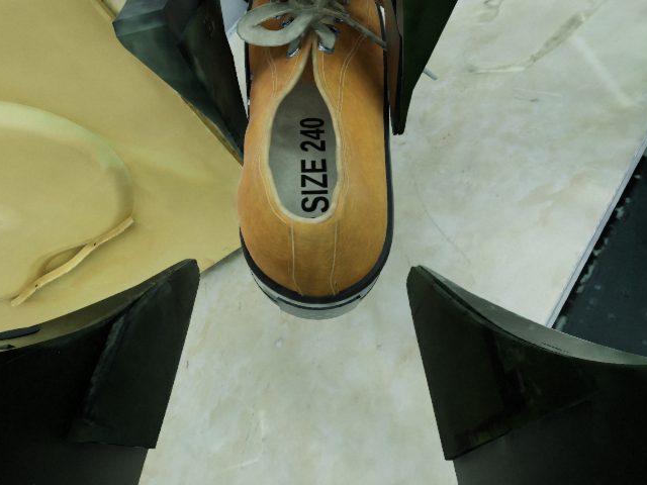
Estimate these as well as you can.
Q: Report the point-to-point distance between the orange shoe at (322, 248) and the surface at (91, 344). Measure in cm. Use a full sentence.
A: The real-world distance between the orange shoe at (322, 248) and the surface at (91, 344) is approximately 6.1 cm.
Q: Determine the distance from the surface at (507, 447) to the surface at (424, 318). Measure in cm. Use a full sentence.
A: distance from the surface at (507, 447) to the surface at (424, 318) is roughly 5.1 cm
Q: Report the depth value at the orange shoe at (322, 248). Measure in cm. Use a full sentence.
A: Seen from the camera, the orange shoe at (322, 248) lies at a depth of 10.0 cm.
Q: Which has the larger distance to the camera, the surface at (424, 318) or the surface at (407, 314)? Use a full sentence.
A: Between the surface at (424, 318) and the surface at (407, 314), the greater distance from the camera belongs to the surface at (407, 314).
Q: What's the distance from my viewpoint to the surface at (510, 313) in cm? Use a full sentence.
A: The surface at (510, 313) lies at roughly 9.6 cm from the camera.
